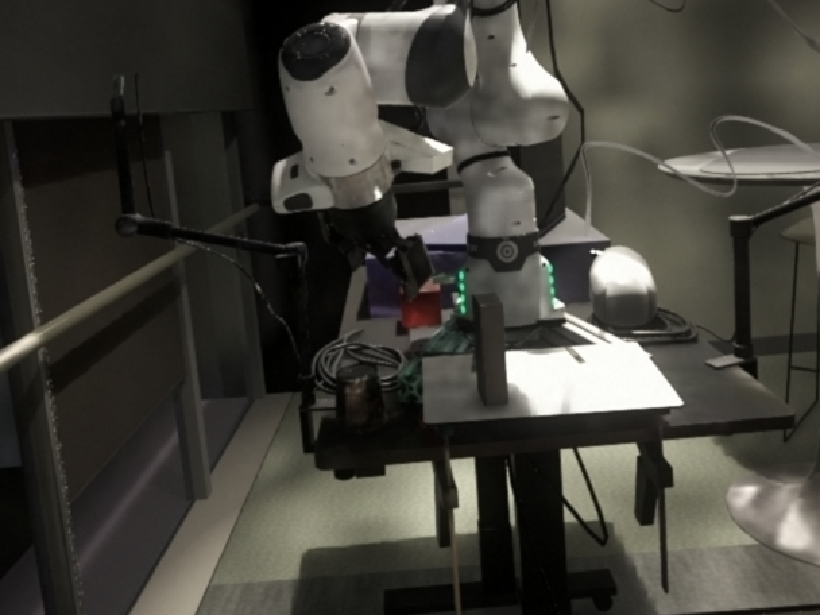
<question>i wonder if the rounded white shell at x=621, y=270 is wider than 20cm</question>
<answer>No.</answer>
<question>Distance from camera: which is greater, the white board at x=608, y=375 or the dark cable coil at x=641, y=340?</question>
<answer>dark cable coil</answer>
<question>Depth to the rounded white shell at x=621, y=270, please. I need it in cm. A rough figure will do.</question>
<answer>133</answer>
